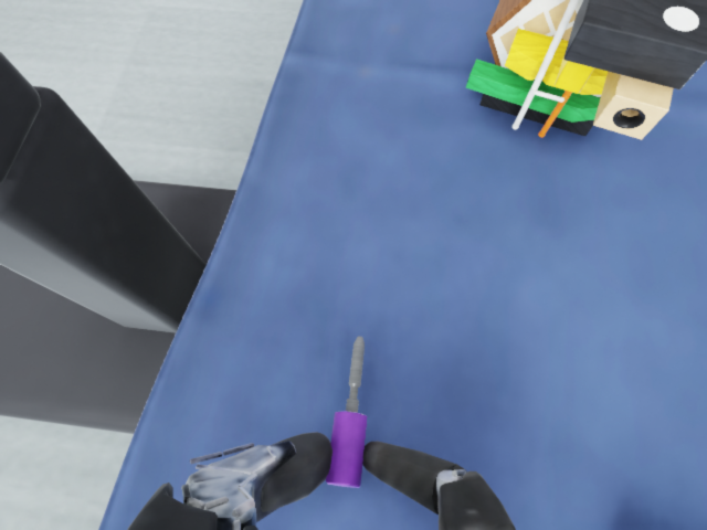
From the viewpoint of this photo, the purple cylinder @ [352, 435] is 16.8 centimeters away.
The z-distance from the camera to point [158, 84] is 123.7 centimeters.
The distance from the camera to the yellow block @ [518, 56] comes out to 22.0 centimeters.
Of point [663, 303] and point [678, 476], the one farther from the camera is point [663, 303].
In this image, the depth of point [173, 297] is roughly 76.1 centimeters.
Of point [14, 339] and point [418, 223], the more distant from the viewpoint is point [14, 339].
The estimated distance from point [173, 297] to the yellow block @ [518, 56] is 68.6 centimeters.
